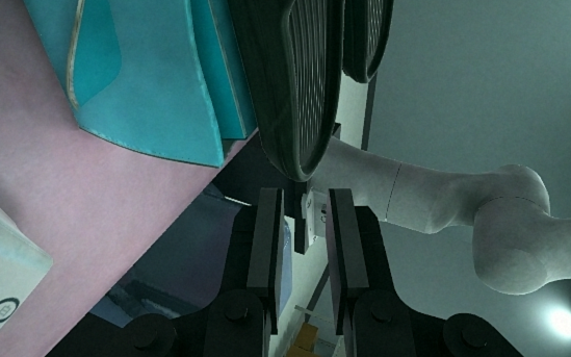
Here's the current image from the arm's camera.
The distance from the camera to point column 366, row 171 comes out to 69 centimetres.
Point column 110, row 42 lies at a distance from the black slipper near column 283, row 23 of about 9 centimetres.
The camera is separated from the black slipper near column 283, row 23 by 17 centimetres.
distance from point column 99, row 212 to point column 366, row 171 is roughly 48 centimetres
